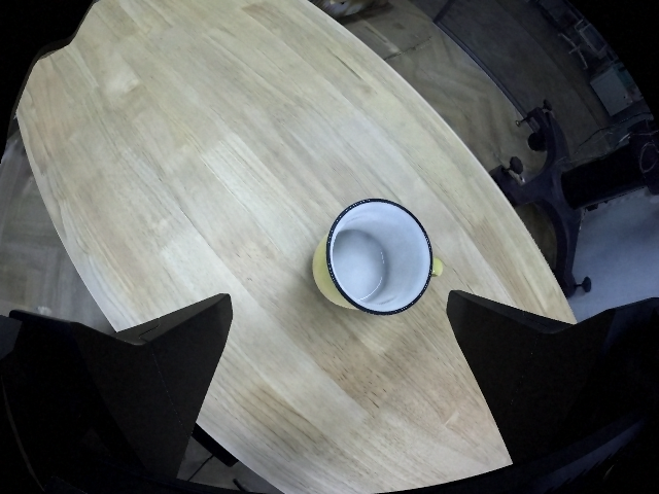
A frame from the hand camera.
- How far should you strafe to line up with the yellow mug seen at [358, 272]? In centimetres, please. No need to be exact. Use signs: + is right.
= 3
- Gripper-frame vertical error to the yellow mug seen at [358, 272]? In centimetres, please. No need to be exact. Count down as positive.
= 6
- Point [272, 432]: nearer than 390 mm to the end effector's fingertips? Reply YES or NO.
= YES.
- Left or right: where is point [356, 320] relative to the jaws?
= right
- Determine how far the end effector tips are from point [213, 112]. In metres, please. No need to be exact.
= 0.31
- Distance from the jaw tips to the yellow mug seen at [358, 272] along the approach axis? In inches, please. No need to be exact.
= 7
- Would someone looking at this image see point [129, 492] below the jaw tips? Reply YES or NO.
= YES.
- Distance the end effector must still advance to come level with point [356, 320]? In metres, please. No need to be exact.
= 0.17
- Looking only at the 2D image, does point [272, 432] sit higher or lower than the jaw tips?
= Lower.
